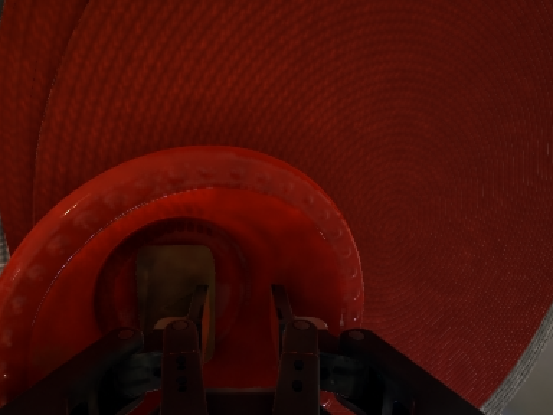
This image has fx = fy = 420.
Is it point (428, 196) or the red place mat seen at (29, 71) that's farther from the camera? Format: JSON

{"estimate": "point (428, 196)"}

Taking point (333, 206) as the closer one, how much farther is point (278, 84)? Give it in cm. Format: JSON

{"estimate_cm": 2.9}

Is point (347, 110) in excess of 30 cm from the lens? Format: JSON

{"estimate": false}

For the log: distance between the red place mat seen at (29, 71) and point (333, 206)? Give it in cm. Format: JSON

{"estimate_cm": 12.6}

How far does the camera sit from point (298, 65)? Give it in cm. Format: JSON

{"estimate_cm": 19.9}

